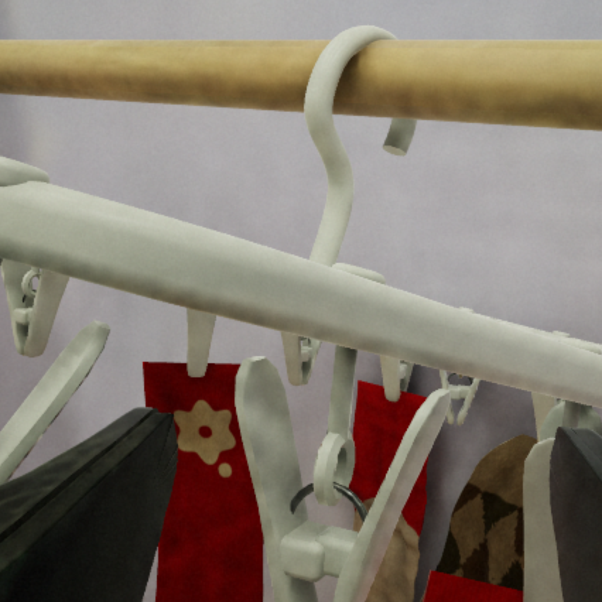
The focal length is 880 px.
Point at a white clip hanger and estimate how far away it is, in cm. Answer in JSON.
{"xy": [578, 370], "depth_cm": 19.2}
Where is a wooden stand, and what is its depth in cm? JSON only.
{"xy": [588, 93], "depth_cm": 28.6}
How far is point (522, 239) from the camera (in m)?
0.539
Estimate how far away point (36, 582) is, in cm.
9.1
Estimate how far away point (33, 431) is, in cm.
12.5
